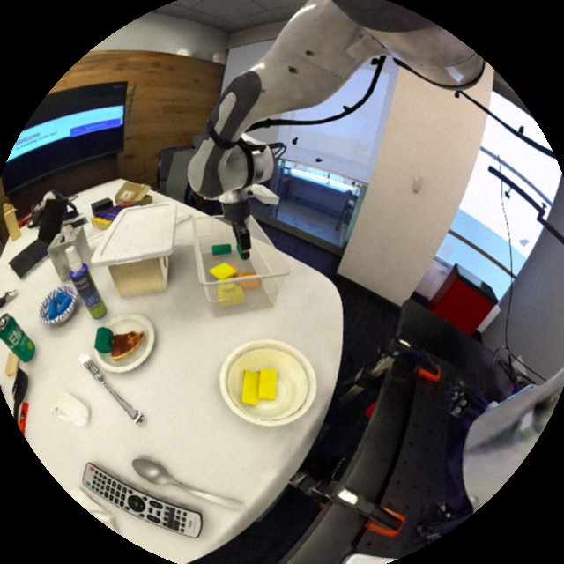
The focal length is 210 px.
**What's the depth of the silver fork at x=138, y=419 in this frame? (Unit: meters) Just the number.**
0.237

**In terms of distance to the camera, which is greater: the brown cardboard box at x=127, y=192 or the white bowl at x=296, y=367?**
brown cardboard box

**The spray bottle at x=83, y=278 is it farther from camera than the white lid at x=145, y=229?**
No

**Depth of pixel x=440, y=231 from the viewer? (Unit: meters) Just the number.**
1.187

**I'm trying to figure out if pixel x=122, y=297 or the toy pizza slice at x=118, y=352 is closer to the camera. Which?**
toy pizza slice at x=118, y=352

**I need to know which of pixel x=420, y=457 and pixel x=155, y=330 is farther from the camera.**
pixel x=155, y=330

